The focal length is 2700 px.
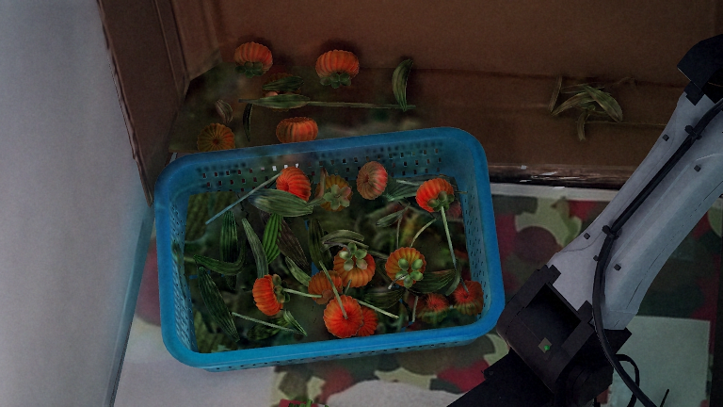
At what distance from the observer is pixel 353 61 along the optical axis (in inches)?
93.89

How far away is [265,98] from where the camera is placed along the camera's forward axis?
2.375 meters

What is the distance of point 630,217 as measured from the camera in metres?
1.903

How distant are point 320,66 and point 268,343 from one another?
273 millimetres

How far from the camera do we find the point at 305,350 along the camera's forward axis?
2.220 meters

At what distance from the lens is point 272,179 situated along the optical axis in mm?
2317

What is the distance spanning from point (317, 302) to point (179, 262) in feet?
0.428

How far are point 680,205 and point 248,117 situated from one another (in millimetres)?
588

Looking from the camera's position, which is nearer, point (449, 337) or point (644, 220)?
point (644, 220)

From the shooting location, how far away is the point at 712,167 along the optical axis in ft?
6.164

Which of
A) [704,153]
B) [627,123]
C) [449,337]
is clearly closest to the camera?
[704,153]

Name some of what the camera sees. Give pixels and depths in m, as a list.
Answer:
- green leaf (268, 236): 2.293 m
- orange flowers (284, 95): 2.374 m

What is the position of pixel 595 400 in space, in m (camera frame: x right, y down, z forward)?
(0.183, 0.154, 2.111)

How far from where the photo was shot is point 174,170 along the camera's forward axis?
2.329 meters

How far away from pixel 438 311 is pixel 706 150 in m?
0.442

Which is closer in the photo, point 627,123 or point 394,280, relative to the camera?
point 394,280

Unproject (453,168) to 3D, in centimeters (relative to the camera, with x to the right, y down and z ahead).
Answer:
(8.0, -3.1, 235.0)

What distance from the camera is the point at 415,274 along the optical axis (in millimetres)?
2266
